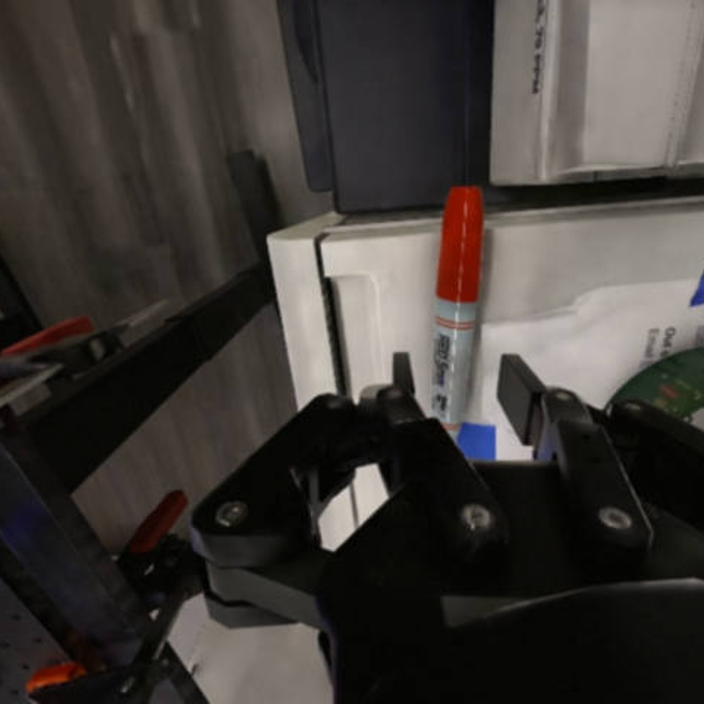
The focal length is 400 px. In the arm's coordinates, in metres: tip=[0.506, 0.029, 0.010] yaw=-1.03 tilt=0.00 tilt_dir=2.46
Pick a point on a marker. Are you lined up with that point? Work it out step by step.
Marker: pixel (452, 323)
Going straight down, the gripper lands at: (443, 346)
Gap right in the image ≈ 0.002 m
Gap up in the image ≈ 0.014 m
Image right, in the arm's axes = (cos(yaw), sin(yaw)) = (cos(-1.03), sin(-1.03)) = (0.515, -0.857)
Image up, in the arm's axes = (-sin(yaw), cos(yaw)) = (0.857, 0.515)
Move = gap right · image right + gap up · image up = 0.002 · (0.515, -0.857) + 0.014 · (0.857, 0.515) = (0.013, 0.005) m
Target = tip + move = (0.506, 0.029) + (0.013, 0.005) = (0.519, 0.034) m
Distance to move = √(0.013² + 0.005²) = 0.014 m
Lined up (within 0.02 m)? 0.014 < 0.02, so yes
